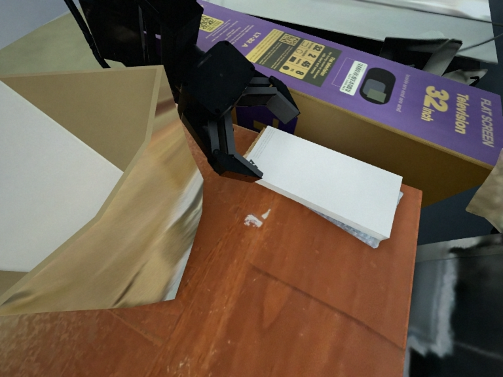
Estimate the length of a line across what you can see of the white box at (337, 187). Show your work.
Actual size ~ 18.3 cm
Edges: (249, 154), (395, 210)
Size in the image = sqrt((395 - 249)**2 + (210 - 154)**2) = 156 px
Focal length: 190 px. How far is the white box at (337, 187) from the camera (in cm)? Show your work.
Distance from the camera = focal length * actual size / size in the image = 190 * 18.3 / 156 = 22.3 cm
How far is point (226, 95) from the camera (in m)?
0.178
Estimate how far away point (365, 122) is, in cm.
23.2
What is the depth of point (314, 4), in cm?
57.7
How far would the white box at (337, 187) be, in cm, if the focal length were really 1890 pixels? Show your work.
Distance from the camera = focal length * actual size / size in the image = 1890 * 18.3 / 156 = 221.7 cm
